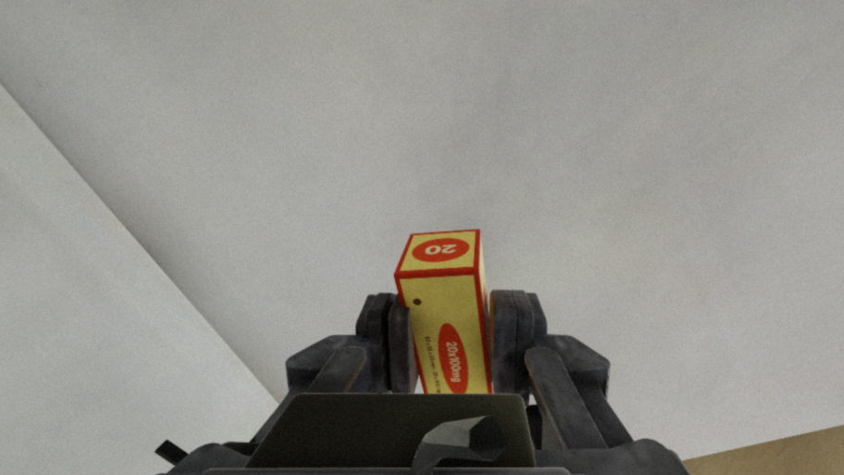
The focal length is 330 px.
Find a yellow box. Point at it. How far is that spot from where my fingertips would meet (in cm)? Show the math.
Where the fingertips would meet: at (455, 316), depth ≈ 14.0 cm
Yellow box: at (453, 262), depth ≈ 10.6 cm
Ahead = object depth − fingertip depth = 10.6 − 14.0 = -3.4 cm
Right of the fingertips ≈ 0.0 cm
Down from the fingertips ≈ -2.7 cm
Distance = √(ahead² + right² + down²) = √((-3.4)² + 0.0² + (-2.7)²) = 4.3 cm
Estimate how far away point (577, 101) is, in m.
0.163
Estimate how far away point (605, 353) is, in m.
0.208
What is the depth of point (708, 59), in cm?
15.0
